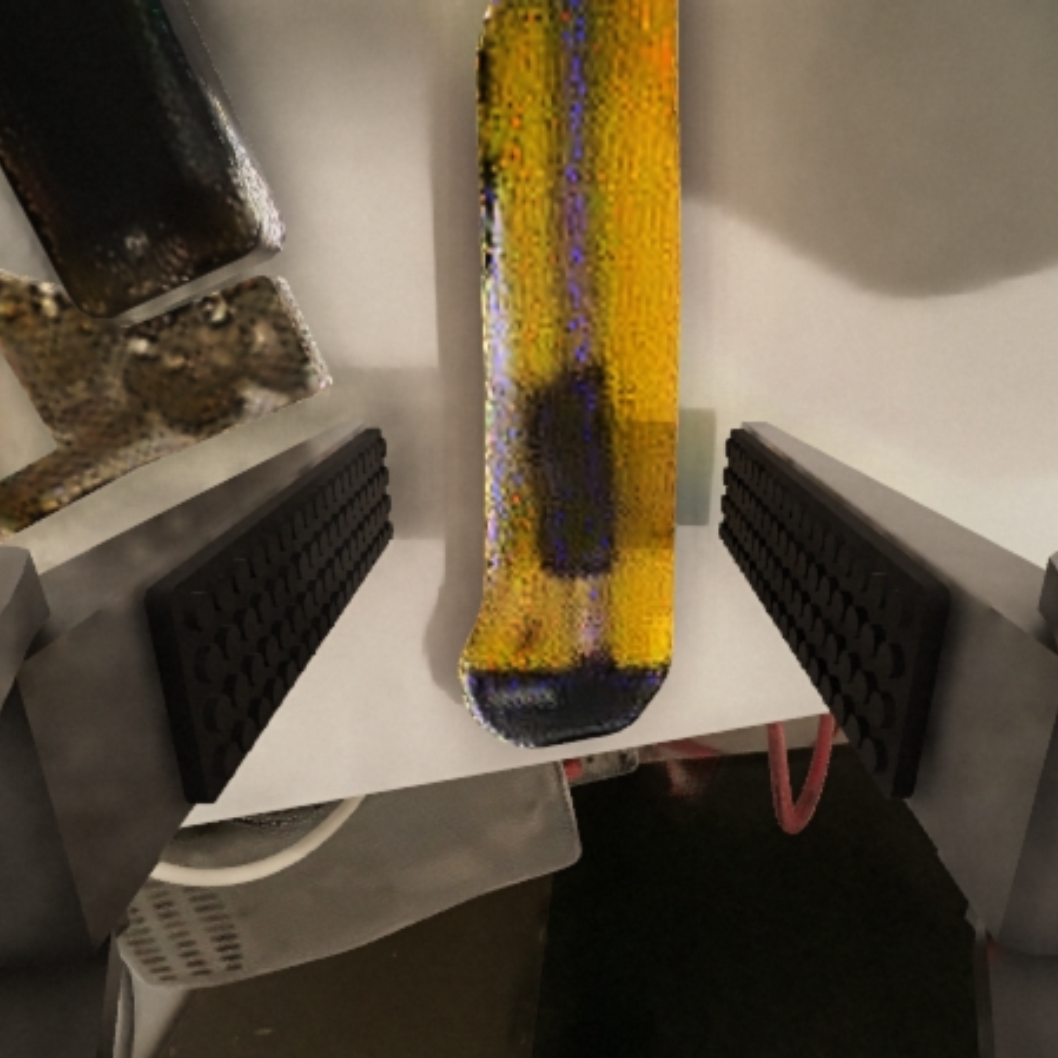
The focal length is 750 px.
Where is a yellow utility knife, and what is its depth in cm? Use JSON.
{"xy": [566, 453], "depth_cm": 12.7}
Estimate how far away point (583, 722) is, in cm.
14.6
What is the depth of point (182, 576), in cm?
6.1
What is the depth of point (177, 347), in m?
0.132
